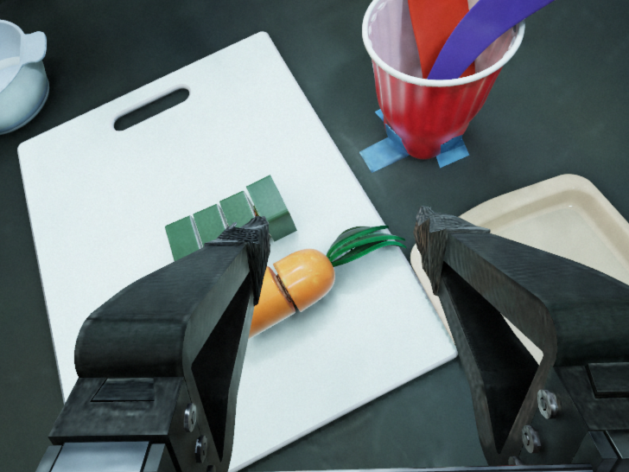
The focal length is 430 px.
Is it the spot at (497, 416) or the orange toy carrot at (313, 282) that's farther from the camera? orange toy carrot at (313, 282)
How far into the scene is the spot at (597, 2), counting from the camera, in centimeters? 39.8
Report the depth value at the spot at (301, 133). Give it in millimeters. 381
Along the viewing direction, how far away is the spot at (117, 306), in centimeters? 8.3
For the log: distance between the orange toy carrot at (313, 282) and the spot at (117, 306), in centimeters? 21.1
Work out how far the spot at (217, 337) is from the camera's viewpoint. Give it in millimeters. 119
